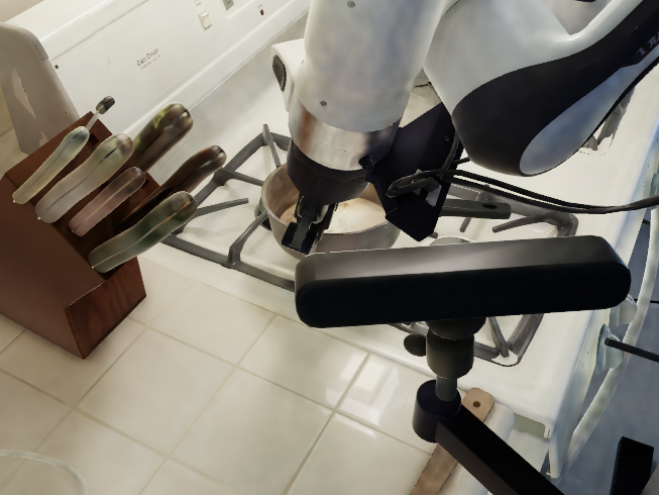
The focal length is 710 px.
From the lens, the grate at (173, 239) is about 34 inches away.
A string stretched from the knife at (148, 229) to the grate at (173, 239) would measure 14 inches.
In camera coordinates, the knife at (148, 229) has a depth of 20 inches.
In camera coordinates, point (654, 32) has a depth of 17 inches.
